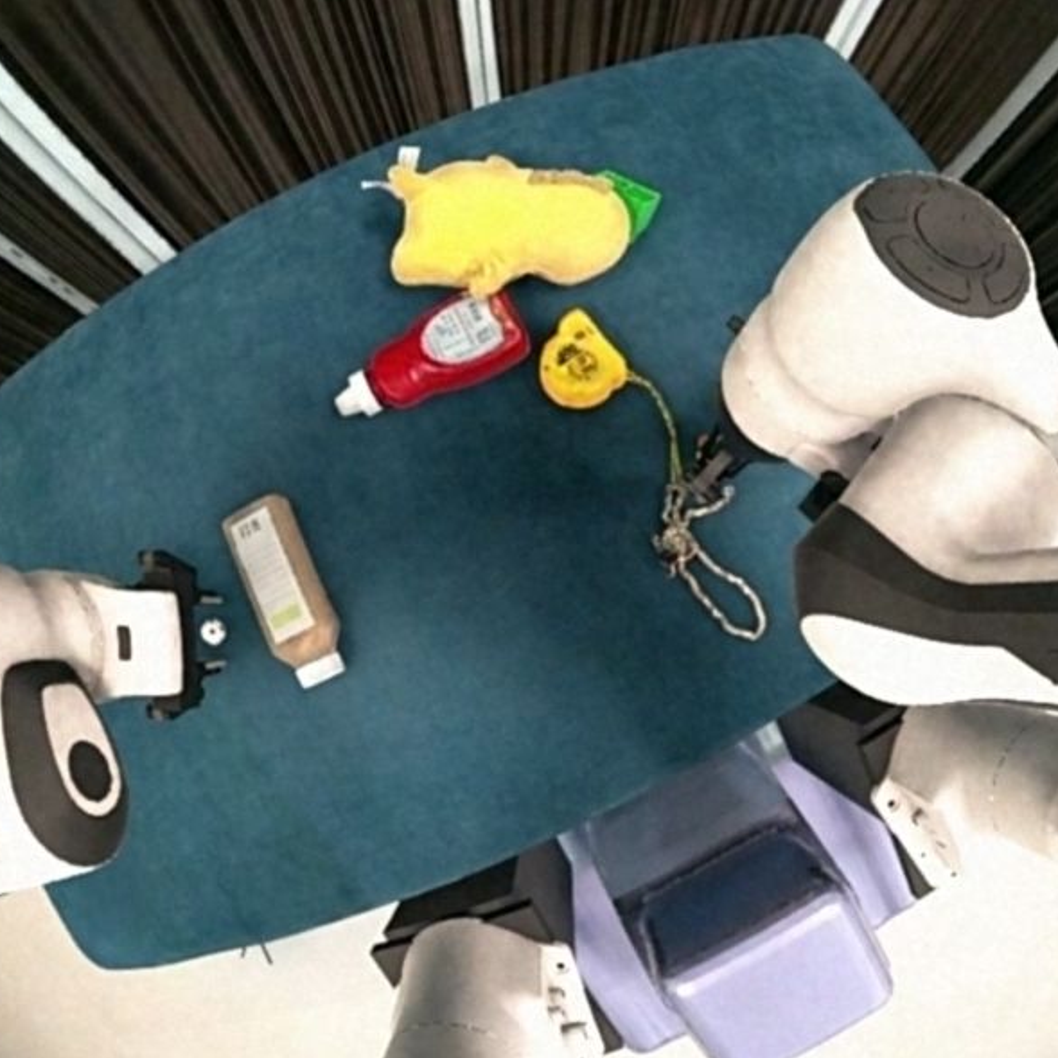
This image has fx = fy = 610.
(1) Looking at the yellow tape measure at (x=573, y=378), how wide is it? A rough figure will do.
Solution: 7 cm
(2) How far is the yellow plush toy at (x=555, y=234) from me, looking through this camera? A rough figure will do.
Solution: 46 cm
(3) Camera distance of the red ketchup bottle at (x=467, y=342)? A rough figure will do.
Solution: 49 cm
